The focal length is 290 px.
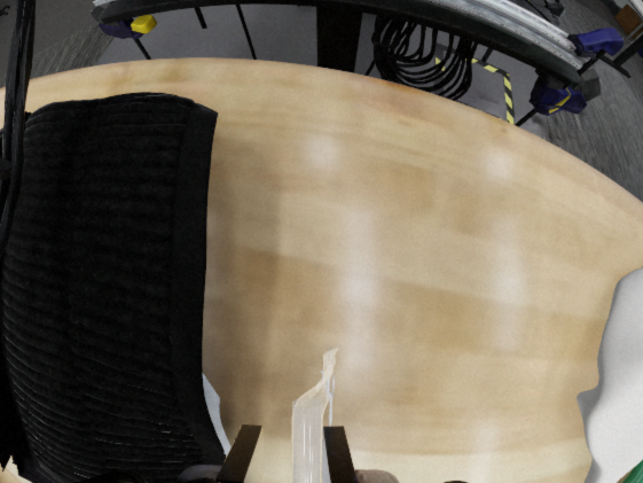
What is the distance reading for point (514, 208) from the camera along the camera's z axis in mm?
126

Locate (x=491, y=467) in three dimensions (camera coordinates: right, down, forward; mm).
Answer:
(94, 120, 105)

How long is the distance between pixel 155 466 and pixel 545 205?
9.01 inches

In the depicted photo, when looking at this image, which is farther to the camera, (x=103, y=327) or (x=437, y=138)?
(x=437, y=138)

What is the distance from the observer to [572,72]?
0.734ft

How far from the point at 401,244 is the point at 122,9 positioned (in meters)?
0.41

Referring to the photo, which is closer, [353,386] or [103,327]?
[103,327]

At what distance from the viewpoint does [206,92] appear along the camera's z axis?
0.13m

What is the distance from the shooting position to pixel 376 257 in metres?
0.12

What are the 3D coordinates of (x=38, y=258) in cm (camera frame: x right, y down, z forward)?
(-11.2, 0.6, 7.7)

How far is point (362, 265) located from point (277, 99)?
8.9 cm

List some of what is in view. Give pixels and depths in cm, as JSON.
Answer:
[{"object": "crumpled white wipe", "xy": [612, 359], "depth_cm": 8.9}, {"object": "clear plastic tube", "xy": [302, 467], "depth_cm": 9.1}]

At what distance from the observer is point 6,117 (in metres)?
0.05

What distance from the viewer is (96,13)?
255mm

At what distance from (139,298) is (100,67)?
179 mm

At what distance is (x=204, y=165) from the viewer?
3.08 inches

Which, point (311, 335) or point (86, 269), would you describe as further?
point (311, 335)

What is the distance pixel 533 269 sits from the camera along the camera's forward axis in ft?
0.40
